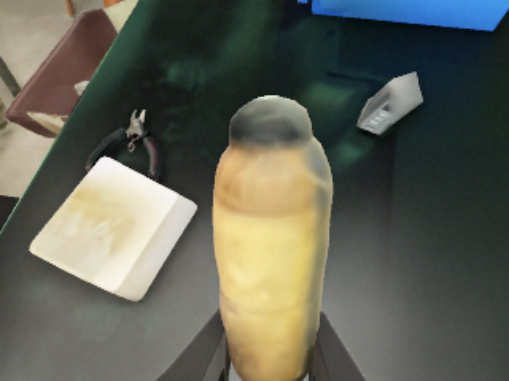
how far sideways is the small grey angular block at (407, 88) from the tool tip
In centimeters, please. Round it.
12 cm right.
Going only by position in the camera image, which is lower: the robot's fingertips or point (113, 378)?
Point (113, 378) is lower in the camera image.
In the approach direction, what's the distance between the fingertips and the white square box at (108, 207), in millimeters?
158 mm or so.
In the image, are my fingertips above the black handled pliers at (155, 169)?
No.
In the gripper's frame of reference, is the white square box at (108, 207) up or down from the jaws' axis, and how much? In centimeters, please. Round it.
The gripper should go 6 cm down.
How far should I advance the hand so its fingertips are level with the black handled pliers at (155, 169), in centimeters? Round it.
21 cm more.
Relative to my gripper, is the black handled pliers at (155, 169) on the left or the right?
left
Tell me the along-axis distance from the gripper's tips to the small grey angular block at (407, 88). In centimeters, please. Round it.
About 31 cm.
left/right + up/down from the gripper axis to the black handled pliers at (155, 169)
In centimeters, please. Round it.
You'd move 11 cm left and 5 cm down.
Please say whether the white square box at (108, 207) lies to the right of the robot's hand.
No
